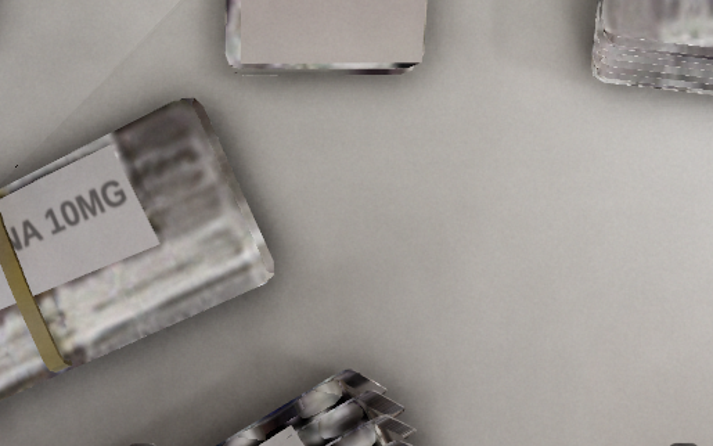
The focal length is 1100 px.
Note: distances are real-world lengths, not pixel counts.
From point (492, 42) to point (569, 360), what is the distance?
7.8 cm

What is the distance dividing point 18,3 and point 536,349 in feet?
0.491

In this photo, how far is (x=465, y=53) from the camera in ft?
0.861

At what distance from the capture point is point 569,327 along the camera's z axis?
26.1 centimetres

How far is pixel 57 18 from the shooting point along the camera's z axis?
0.267m

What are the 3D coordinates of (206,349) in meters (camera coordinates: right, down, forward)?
(-0.036, 0.030, 0.265)

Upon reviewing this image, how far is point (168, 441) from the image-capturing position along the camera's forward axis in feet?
0.870

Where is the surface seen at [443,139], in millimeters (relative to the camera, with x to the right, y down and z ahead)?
(21, -20, 262)

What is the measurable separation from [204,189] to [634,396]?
0.370 feet

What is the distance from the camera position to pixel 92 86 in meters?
0.267

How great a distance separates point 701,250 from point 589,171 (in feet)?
0.107

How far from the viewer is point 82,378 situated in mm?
266

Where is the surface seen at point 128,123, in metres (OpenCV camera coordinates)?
(-0.052, -0.023, 0.254)

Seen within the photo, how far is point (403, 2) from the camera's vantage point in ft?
0.796

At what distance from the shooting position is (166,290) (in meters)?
0.253

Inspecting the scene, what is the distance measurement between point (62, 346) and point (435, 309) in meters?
0.087

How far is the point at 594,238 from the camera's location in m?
0.260
